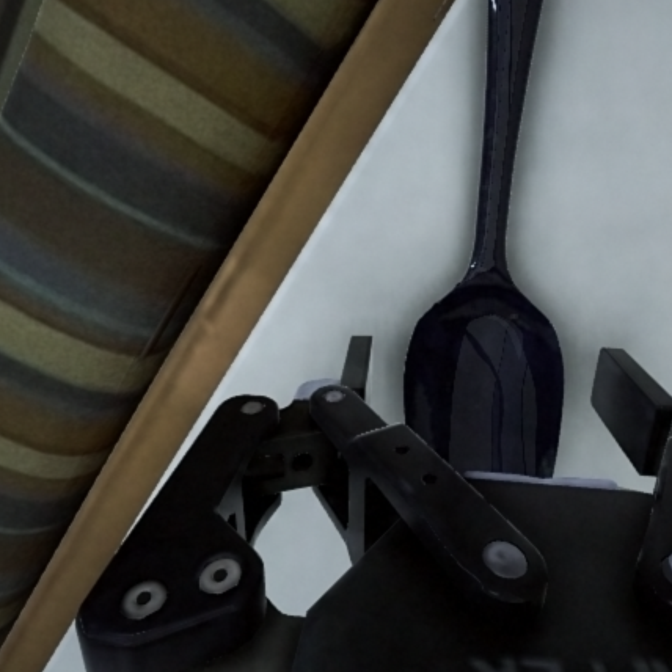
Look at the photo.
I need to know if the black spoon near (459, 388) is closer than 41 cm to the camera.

yep

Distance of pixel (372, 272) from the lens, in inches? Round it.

Depth: 7 in.

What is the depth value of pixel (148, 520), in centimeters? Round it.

I'd estimate 8 cm.

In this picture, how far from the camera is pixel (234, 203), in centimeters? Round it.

23 cm from the camera.

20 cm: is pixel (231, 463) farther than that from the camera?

nope

